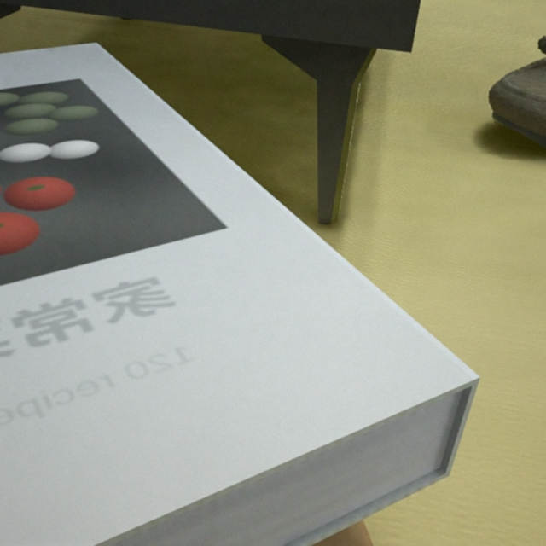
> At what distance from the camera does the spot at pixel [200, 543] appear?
16.0 cm
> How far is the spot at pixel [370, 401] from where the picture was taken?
17.3 cm
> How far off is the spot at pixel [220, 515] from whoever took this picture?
15.9 cm
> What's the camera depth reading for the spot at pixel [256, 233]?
23.0 cm
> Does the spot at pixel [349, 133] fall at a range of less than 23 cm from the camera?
No
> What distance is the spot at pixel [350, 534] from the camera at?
23.5 cm
